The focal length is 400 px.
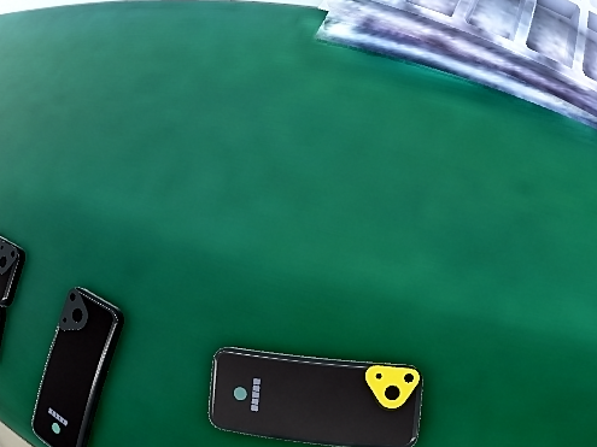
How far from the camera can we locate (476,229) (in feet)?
0.71

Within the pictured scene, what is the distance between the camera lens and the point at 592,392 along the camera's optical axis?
175mm

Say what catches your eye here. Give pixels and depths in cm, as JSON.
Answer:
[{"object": "yellow triangular plate", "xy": [387, 376], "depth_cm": 19.0}, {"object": "black phone cover", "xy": [65, 366], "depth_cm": 21.9}, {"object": "white tray", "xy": [450, 0], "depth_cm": 24.4}]

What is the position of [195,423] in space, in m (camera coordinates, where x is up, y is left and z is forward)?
(-0.115, 0.062, 0.207)

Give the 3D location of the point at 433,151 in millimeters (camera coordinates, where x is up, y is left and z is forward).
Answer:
(45, -83, 233)

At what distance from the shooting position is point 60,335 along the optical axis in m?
0.23

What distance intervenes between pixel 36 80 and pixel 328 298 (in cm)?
34.0

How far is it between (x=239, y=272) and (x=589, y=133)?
0.830 ft

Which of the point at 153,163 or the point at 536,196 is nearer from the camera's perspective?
the point at 536,196

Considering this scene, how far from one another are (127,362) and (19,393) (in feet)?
0.35

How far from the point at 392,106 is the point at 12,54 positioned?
0.41m

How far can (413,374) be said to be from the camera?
0.19 metres

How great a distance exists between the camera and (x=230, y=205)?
0.796 ft

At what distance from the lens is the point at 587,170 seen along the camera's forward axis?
21.4 cm

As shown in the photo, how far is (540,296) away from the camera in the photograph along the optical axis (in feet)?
0.65

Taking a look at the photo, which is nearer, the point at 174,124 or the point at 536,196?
the point at 536,196

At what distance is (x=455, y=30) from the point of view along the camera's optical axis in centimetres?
22.1

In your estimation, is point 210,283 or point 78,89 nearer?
point 210,283
